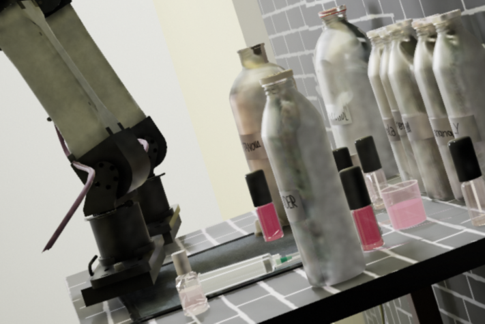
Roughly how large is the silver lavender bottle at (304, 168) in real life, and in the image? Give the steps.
Actual size: about 20.6 cm
Endpoints: (277, 80), (339, 282)
Size in pixels = sqrt((339 - 277)^2 + (282 - 80)^2) = 211 px
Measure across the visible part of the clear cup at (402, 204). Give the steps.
Actual size: about 4.2 cm
Endpoints: (386, 210), (422, 199)
Size in pixels = sqrt((422 - 386)^2 + (210 - 199)^2) = 38 px
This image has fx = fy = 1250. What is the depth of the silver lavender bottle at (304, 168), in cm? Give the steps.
Depth = focal length * actual size / size in pixels = 1250 * 20.6 / 211 = 122.0 cm
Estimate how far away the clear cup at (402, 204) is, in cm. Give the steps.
Depth = focal length * actual size / size in pixels = 1250 * 4.2 / 38 = 138.2 cm
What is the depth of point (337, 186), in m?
1.230
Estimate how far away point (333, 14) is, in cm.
178.3
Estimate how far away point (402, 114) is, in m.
1.504
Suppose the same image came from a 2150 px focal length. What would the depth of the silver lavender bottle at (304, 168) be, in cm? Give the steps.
Depth = focal length * actual size / size in pixels = 2150 * 20.6 / 211 = 209.9 cm
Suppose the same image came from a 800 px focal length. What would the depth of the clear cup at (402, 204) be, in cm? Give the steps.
Depth = focal length * actual size / size in pixels = 800 * 4.2 / 38 = 88.4 cm
